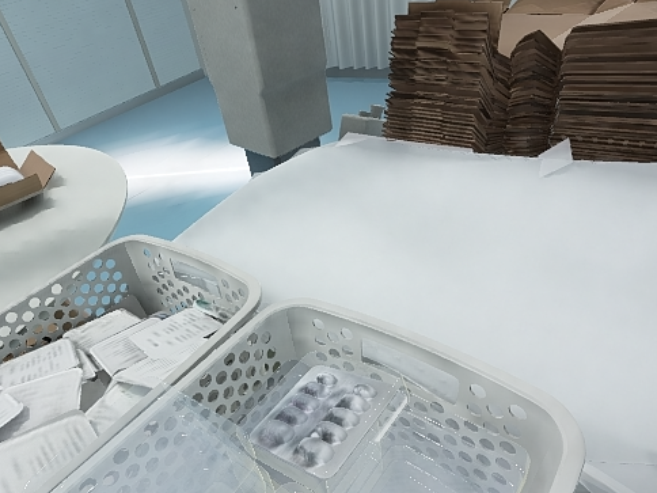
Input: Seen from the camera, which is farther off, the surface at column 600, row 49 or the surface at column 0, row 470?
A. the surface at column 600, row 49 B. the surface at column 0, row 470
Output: A
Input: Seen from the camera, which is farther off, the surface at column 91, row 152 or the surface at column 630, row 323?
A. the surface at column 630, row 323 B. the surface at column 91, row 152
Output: B
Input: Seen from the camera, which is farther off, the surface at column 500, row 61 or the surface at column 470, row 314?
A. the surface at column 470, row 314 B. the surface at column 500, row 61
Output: B
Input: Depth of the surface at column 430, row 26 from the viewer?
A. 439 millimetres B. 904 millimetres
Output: A
